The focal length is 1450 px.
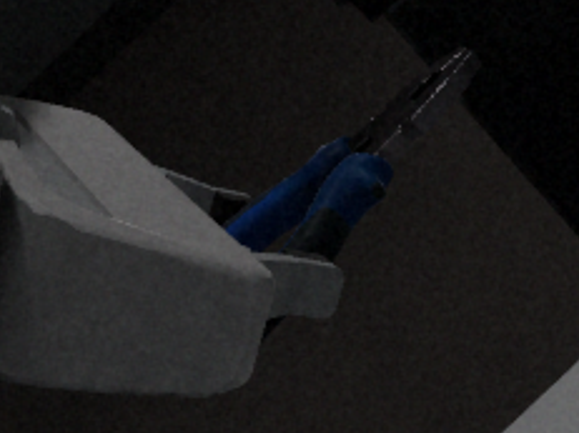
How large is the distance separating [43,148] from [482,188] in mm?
1743

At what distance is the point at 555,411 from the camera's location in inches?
25.32

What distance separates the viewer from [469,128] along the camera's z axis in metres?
2.322

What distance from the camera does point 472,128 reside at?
2317 millimetres

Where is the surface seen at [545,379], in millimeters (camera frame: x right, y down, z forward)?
(324, 207, 1813)

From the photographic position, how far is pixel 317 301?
0.462 metres

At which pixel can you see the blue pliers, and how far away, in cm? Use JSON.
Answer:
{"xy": [357, 166], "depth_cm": 48.6}

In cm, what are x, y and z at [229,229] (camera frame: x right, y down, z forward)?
(-2.1, 0.4, 51.3)

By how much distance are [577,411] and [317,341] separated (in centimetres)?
159.2

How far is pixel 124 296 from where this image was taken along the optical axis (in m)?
0.378

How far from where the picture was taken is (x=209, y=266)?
1.254 feet

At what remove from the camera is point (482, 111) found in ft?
3.905

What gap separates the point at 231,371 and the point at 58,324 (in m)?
0.049

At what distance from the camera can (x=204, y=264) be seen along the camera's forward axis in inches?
15.03
